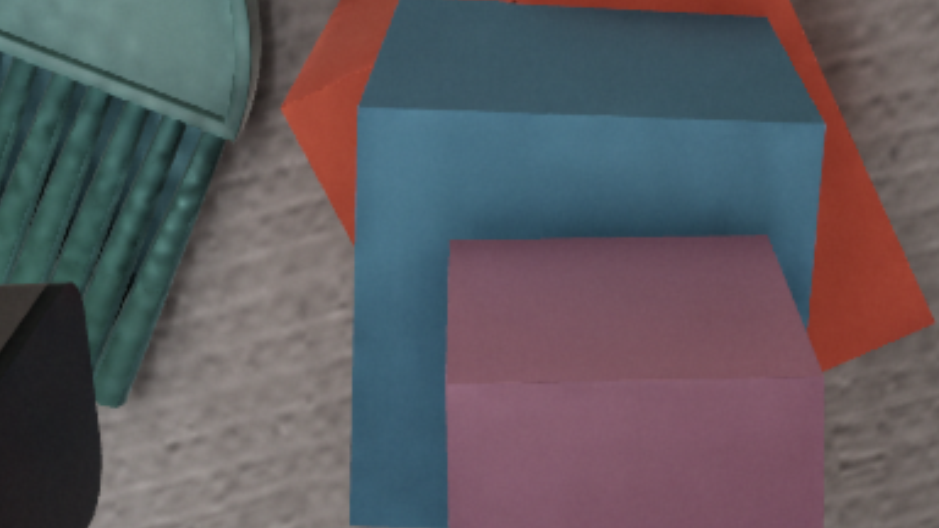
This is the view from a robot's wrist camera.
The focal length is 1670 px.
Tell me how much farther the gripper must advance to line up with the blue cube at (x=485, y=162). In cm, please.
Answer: 2.8
